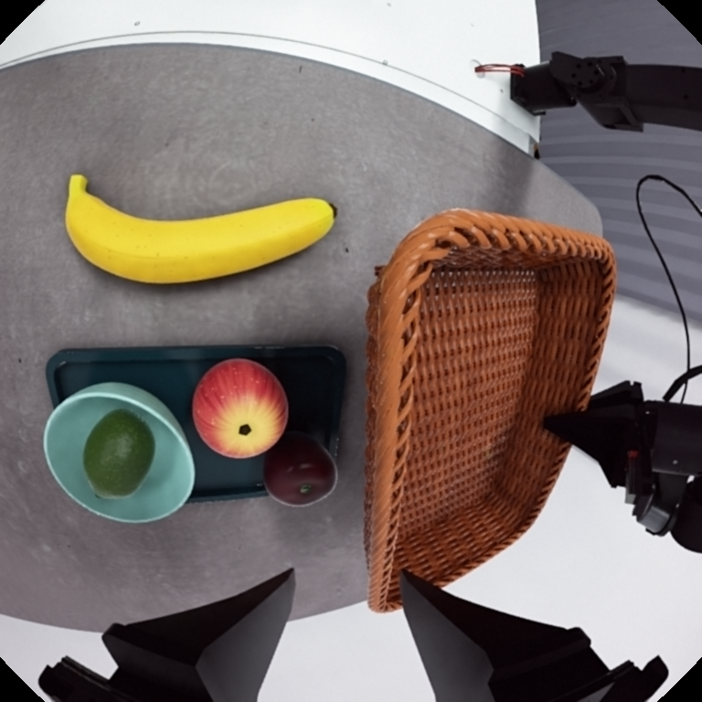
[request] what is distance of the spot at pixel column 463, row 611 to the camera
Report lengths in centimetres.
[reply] 6.6 cm
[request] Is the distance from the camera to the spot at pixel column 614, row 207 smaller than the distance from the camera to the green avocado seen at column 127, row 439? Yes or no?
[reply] No
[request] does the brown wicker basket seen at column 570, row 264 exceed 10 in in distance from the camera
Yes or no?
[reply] No
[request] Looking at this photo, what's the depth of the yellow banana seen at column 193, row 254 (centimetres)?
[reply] 17.4 cm
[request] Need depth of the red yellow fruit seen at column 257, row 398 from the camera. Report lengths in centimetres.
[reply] 19.4 cm
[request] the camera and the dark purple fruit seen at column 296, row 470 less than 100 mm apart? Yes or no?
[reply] No
